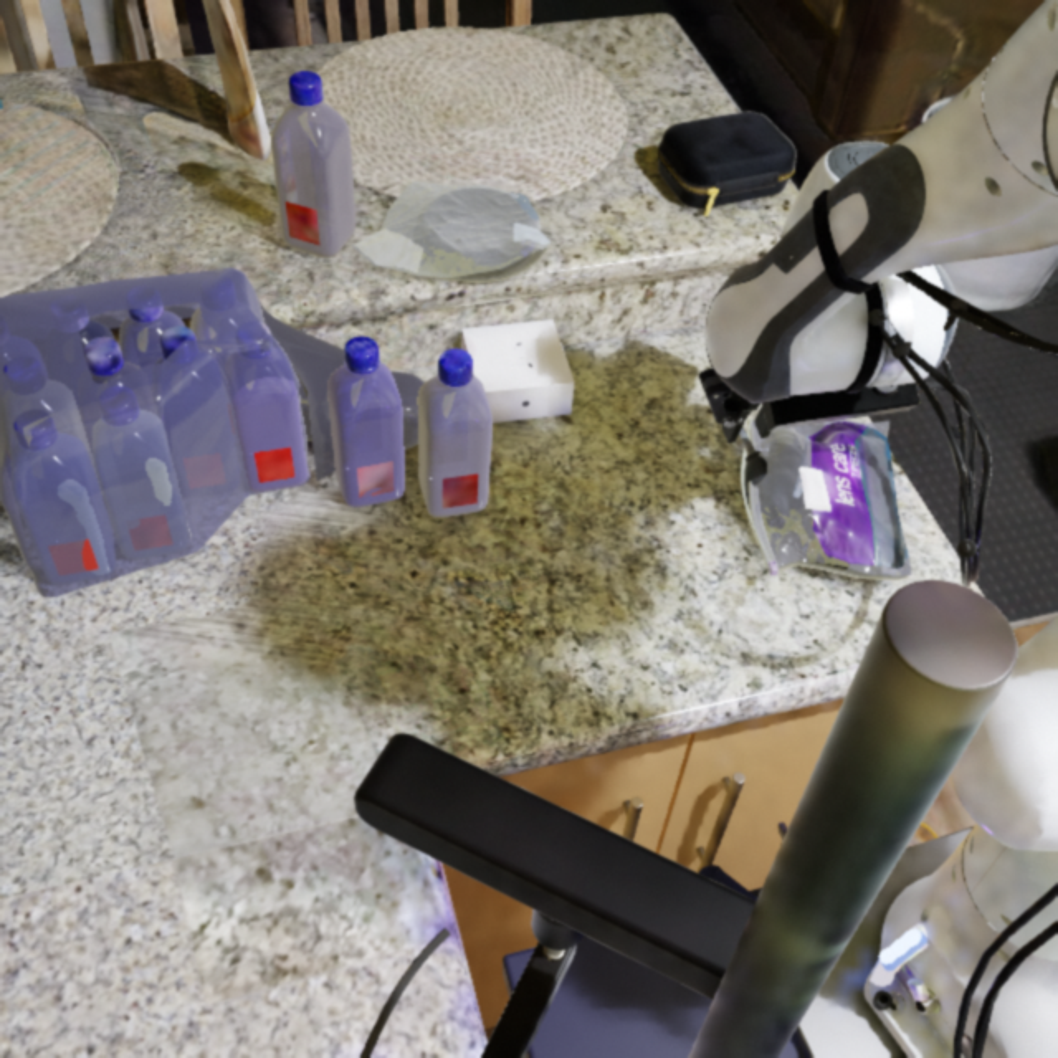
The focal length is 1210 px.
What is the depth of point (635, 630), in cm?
109.5
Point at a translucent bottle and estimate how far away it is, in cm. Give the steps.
Position in the image: (309, 205)
Opposite edges: (308, 106), (319, 256)
Span in the image = √((319 - 308)² + (256 - 106)²) = 150 px
Actual span ≈ 15.3 cm
Depth = focal length · actual span / span in the image = 1210 · 15.3 / 150 = 123.4 cm
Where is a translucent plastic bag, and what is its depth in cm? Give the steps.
Position in the image: (424, 232)
Opposite edges: (380, 228), (545, 237)
Span in the image = √((545 - 380)² + (237 - 228)²) = 165 px
Actual span ≈ 17.4 cm
Depth = focal length · actual span / span in the image = 1210 · 17.4 / 165 = 127.6 cm
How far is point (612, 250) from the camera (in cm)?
126.4
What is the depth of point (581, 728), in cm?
102.7
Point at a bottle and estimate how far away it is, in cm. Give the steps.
Position in the image: (273, 460)
Opposite edges: (240, 438), (302, 428)
Span in the image = √((302 - 240)² + (438 - 428)²) = 63 px
Actual span ≈ 5.7 cm
Depth = focal length · actual span / span in the image = 1210 · 5.7 / 63 = 109.5 cm
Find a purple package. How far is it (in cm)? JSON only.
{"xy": [799, 514], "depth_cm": 111.7}
